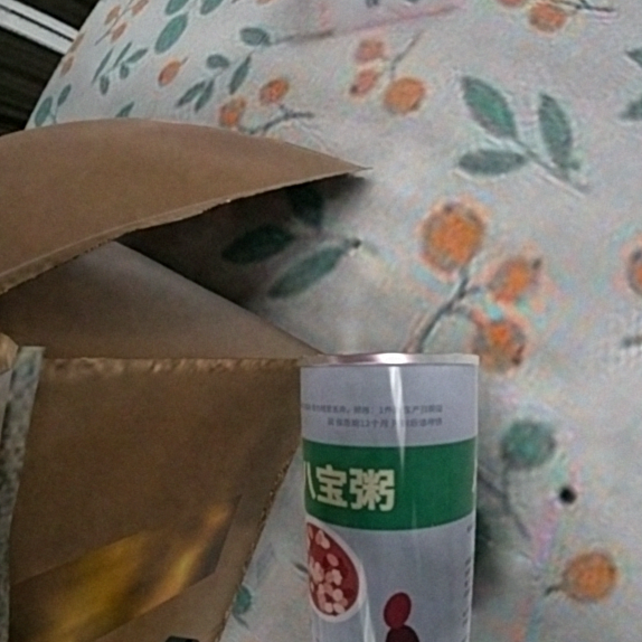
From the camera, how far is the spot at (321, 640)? about 5in
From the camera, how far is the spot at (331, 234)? about 9in
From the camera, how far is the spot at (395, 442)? about 5in
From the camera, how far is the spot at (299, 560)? about 8in
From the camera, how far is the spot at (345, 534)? about 5in
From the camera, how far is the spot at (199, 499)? about 6in
